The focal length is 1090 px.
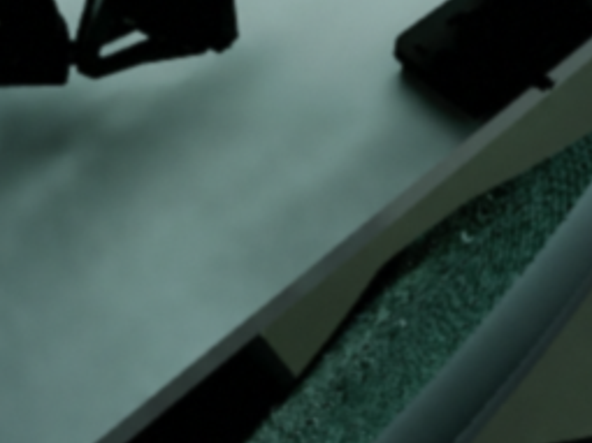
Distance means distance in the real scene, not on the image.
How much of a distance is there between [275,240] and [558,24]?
222 mm

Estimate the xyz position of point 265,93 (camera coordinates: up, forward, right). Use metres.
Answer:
(0.079, 0.670, -0.019)

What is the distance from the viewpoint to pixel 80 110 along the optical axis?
26.17 inches

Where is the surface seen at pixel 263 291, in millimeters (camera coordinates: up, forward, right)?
(-38, 590, -18)

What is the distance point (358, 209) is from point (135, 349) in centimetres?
14.9

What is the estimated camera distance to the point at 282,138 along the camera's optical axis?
2.134ft

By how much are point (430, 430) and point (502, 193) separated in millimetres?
202

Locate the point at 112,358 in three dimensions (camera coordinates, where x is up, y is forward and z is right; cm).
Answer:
(-7.1, 56.8, -9.6)

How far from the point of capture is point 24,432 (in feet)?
1.790

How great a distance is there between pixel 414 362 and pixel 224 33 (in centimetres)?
26.1

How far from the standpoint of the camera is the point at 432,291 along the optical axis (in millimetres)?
454

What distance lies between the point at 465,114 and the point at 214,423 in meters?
0.314

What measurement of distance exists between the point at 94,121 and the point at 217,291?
0.145 meters

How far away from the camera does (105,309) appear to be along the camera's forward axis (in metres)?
0.585

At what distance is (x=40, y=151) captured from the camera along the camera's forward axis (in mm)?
647

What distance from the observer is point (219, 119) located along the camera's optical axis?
0.659m

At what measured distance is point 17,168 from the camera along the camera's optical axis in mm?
640

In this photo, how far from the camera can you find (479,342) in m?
0.319
